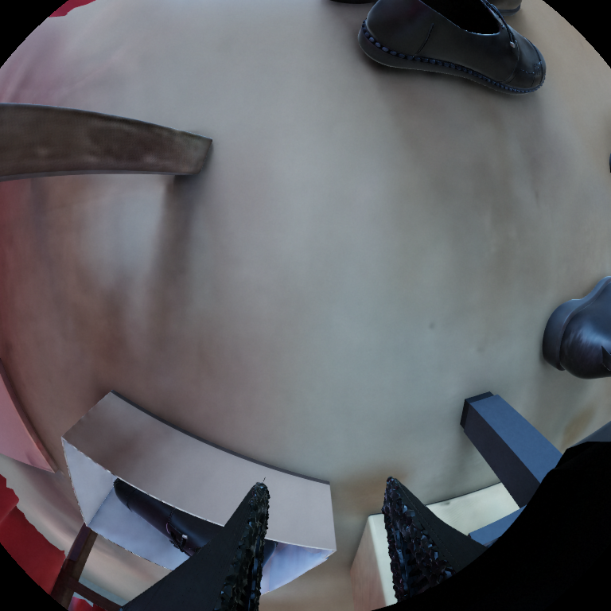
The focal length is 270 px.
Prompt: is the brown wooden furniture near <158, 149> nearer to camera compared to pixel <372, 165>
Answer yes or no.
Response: Yes.

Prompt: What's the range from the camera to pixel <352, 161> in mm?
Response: 200 mm.

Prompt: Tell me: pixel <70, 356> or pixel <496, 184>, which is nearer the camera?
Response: Pixel <496, 184>.

